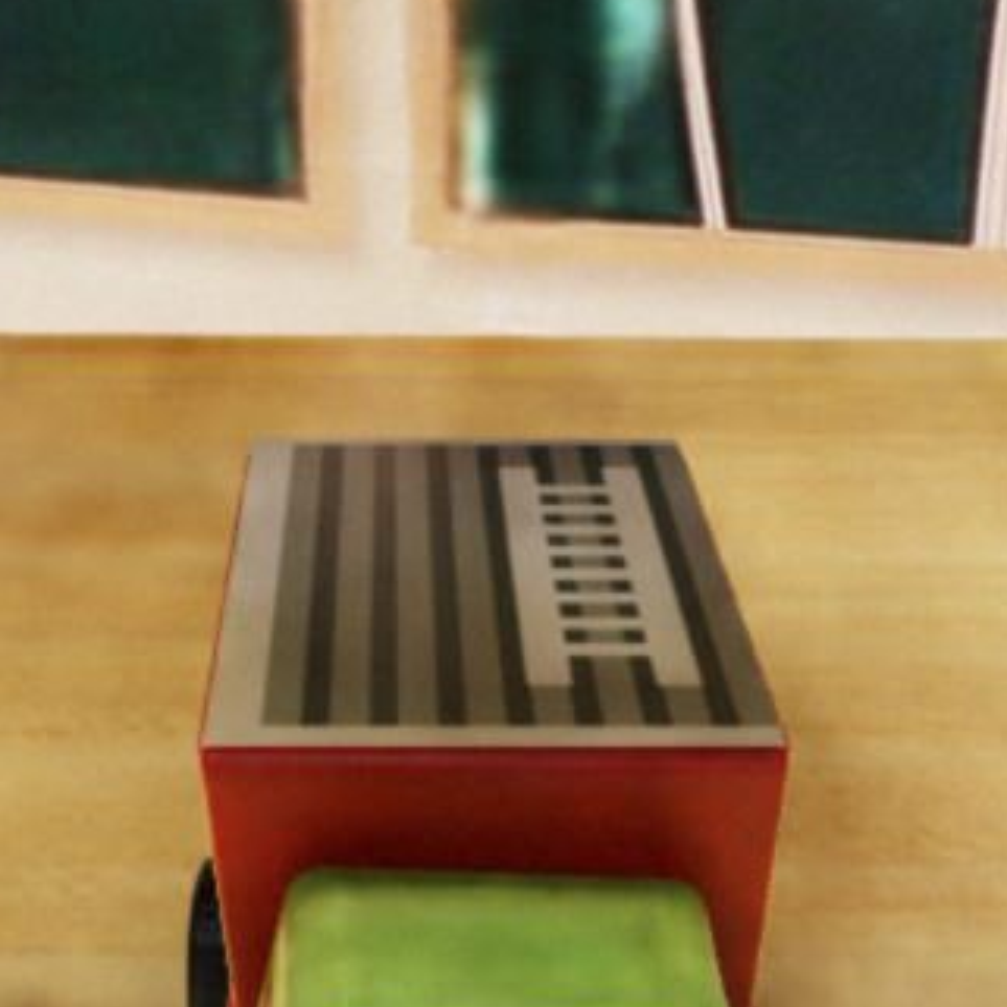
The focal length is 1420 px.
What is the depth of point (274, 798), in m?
0.061
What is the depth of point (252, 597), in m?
0.070
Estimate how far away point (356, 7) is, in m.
0.371
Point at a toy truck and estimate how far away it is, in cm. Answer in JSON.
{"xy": [544, 1002], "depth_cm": 5.6}
